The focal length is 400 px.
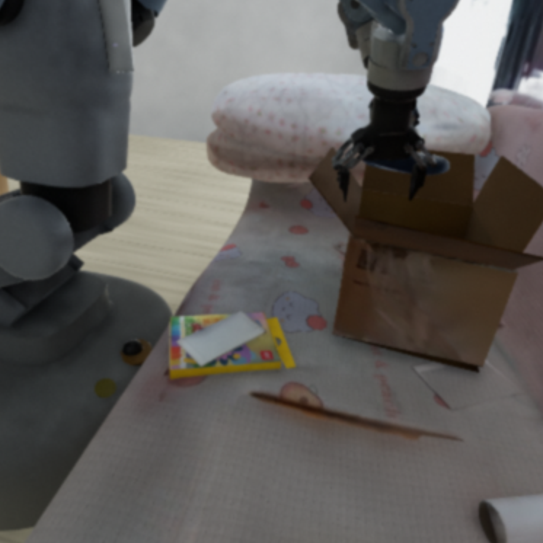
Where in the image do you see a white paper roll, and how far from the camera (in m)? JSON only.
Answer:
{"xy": [530, 514], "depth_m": 0.483}

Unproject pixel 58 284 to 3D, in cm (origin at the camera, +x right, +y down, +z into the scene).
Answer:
(-45.7, 1.8, 87.4)

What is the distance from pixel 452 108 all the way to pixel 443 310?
0.634 meters

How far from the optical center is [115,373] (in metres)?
0.824

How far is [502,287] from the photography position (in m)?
0.626

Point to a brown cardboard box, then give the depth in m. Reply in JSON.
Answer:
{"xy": [411, 287], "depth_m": 0.667}

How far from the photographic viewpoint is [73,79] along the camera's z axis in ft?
1.774

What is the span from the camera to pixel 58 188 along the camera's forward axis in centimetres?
66.3

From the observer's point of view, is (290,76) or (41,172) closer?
(41,172)

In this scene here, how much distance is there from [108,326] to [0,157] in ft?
1.408

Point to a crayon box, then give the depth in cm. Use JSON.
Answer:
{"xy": [236, 360], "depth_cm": 65.9}

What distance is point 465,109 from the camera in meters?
1.028

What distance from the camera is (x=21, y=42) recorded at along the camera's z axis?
491 millimetres

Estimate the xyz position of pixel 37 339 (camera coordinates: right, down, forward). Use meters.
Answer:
(-0.434, 0.116, 0.771)

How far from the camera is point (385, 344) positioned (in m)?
0.730

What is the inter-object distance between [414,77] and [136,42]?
24.74 inches

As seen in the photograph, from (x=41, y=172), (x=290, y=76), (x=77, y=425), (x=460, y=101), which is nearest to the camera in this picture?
(x=41, y=172)

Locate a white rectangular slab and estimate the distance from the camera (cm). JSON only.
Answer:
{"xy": [201, 351], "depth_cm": 66.2}

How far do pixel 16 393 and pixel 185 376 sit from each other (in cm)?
34.6

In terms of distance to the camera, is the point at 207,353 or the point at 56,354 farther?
the point at 56,354

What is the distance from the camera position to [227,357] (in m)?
0.662
